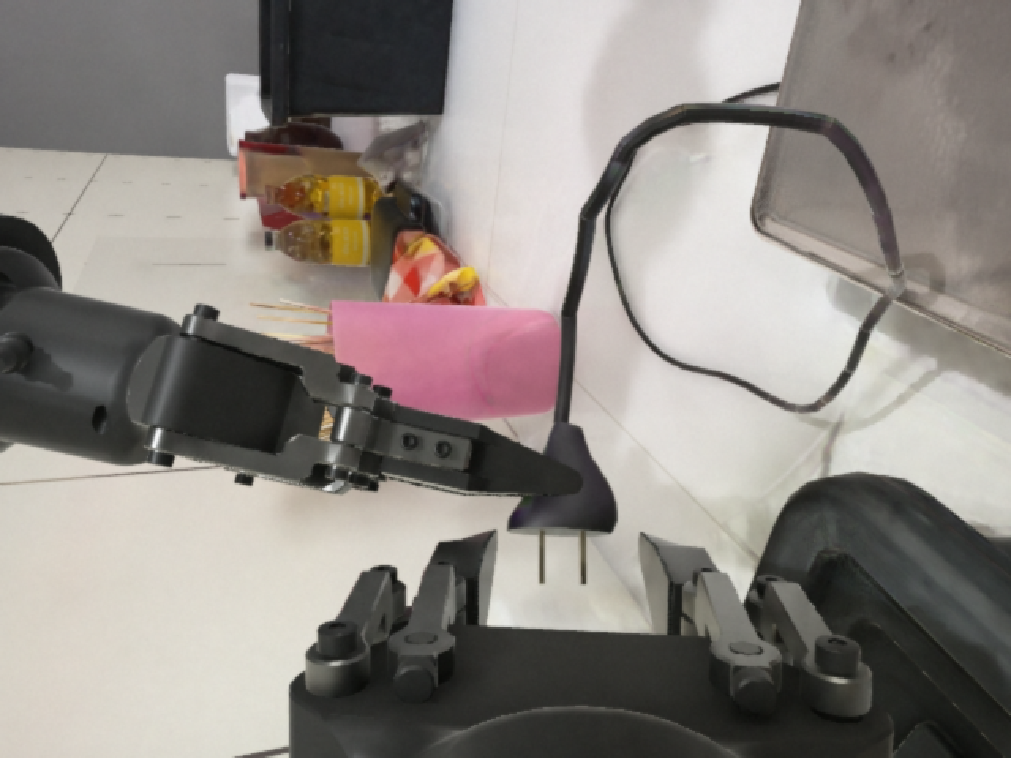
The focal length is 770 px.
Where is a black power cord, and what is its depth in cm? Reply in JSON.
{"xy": [596, 199], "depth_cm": 20.7}
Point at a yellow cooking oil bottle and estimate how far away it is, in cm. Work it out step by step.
Position in the image: (326, 242)
Opposite edges: (316, 265), (318, 218)
Size in the image = √((318 − 316)² + (265 − 218)²) = 47 px
Actual size ≈ 8.3 cm
Distance = focal length × actual size ÷ size in the image = 770 × 8.3 ÷ 47 = 136.0 cm
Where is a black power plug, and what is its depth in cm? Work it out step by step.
Position in the image: (569, 441)
Opposite edges: (538, 495), (612, 531)
Size in the image = √((612 − 538)² + (531 − 495)²) = 82 px
Actual size ≈ 2.6 cm
Distance = focal length × actual size ÷ size in the image = 770 × 2.6 ÷ 82 = 24.4 cm
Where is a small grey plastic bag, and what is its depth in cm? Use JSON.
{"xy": [409, 147], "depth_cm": 128.4}
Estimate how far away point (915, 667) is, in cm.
24.0
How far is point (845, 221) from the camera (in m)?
0.309
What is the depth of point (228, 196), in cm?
197.2
